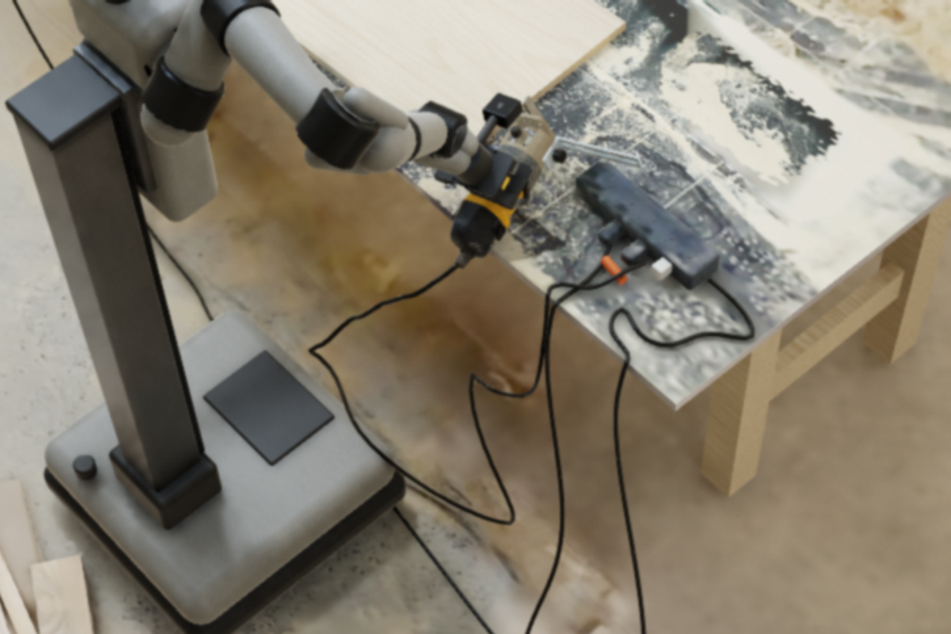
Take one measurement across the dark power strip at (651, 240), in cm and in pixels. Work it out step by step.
True span ≈ 24.3 cm
Edge pixels: (576, 178), (701, 282)
Span in the image = √((701 − 576)² + (282 − 178)²) = 163 px
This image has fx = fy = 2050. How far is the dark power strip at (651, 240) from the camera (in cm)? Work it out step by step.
Distance = focal length × true span / span in the image = 2050 × 24.3 / 163 = 305.6 cm
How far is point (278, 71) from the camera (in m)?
2.516
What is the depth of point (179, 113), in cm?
266.8
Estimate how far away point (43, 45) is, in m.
4.511
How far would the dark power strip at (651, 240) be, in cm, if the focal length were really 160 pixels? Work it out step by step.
Distance = focal length × true span / span in the image = 160 × 24.3 / 163 = 23.9 cm
